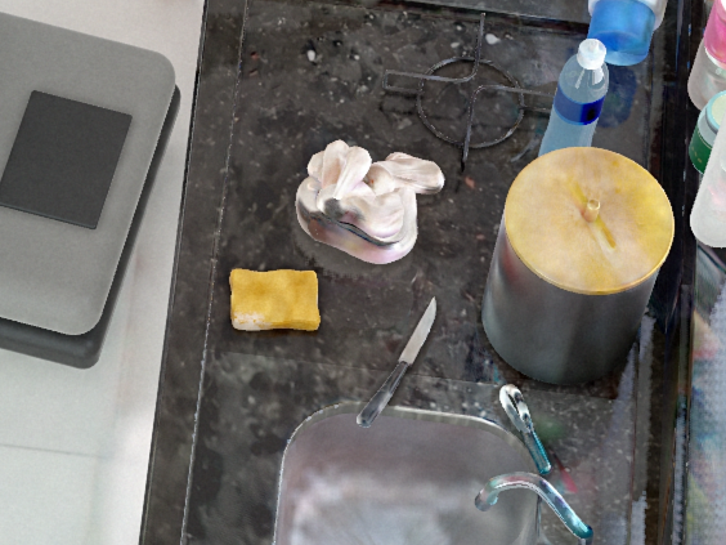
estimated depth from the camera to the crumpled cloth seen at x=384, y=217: 422 cm
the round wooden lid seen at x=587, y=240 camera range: 404 cm
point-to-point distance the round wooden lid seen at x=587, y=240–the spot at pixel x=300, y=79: 51 cm
